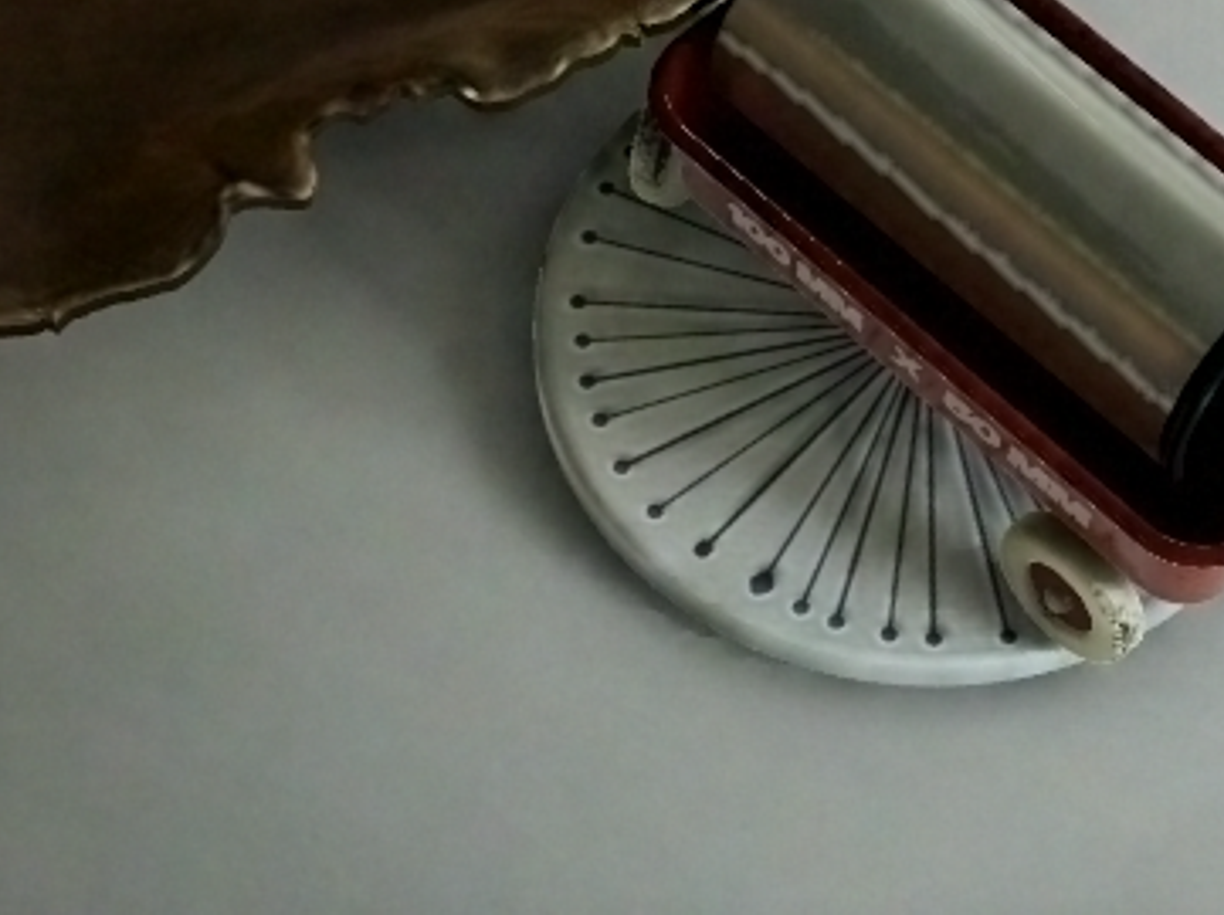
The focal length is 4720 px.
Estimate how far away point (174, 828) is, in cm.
58.7
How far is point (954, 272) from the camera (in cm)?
58.3
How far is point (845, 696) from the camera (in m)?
0.60
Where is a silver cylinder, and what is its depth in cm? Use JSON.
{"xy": [1042, 208], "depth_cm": 57.3}
